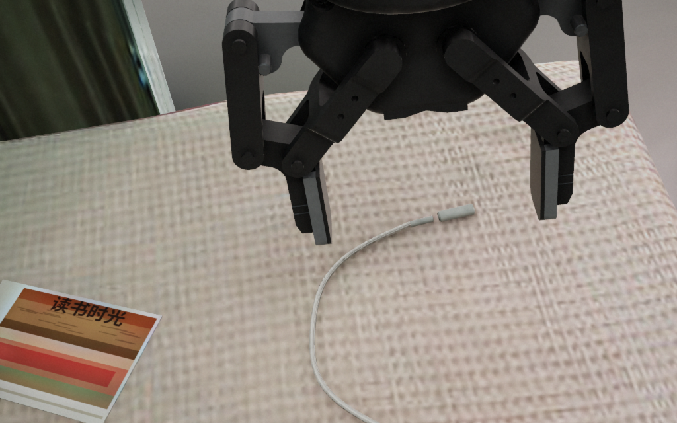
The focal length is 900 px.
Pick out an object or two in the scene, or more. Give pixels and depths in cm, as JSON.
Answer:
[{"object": "white cable", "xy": [335, 268], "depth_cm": 66.8}]

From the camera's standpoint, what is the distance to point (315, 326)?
0.637 m

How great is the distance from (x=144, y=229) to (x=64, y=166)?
11.4 centimetres

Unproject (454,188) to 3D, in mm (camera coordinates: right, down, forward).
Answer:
(92, -18, 712)

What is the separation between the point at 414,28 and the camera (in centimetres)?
30.9

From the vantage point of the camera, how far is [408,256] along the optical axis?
2.203 ft

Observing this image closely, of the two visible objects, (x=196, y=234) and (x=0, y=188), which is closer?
(x=196, y=234)

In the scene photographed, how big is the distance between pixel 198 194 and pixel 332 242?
0.127m

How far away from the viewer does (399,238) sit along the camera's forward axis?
0.684 m

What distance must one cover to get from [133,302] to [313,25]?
16.25 inches

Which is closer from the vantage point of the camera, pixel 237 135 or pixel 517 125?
pixel 237 135

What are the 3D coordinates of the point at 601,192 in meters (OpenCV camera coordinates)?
(0.203, -0.015, 0.692)

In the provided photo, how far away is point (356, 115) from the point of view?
0.324 meters

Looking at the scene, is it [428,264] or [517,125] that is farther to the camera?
[517,125]

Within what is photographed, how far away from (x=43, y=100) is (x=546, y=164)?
0.783 meters

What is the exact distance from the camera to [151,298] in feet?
2.206

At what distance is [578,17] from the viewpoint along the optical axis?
1.025 ft

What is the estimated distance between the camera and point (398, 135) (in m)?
0.758
